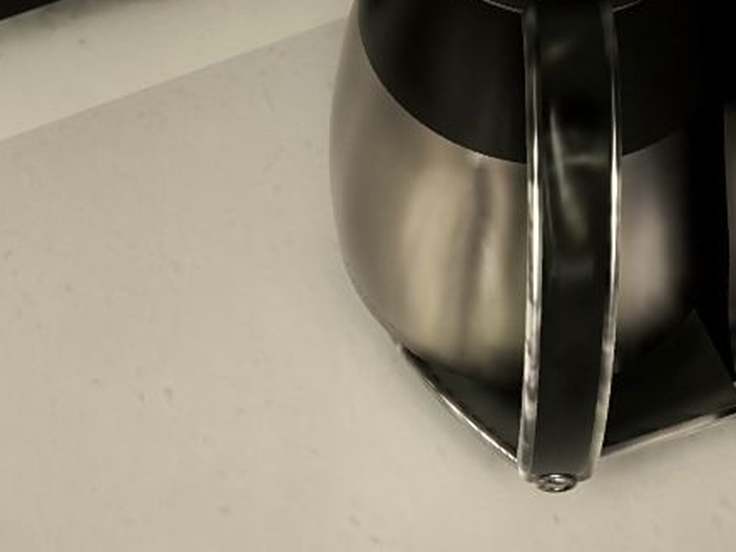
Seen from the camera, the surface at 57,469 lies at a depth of 0.468m.
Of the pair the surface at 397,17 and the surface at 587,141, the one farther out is the surface at 397,17.
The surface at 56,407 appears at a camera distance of 0.479m.
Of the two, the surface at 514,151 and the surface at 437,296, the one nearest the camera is the surface at 514,151.
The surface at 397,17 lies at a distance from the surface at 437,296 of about 0.104m.
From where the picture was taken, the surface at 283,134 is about 0.529m away.
